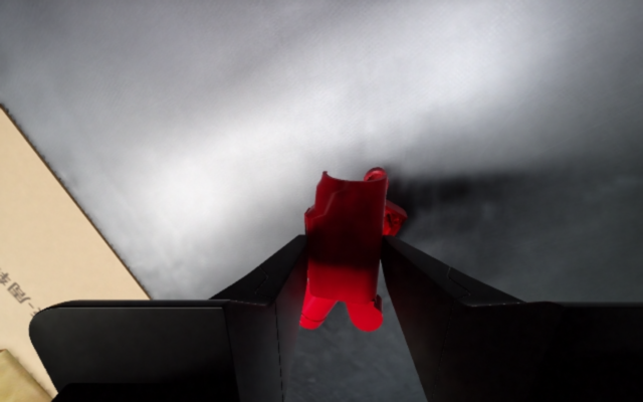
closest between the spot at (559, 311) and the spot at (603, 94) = spot at (559, 311)
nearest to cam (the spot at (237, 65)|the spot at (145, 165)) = spot at (237, 65)
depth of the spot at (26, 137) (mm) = 207
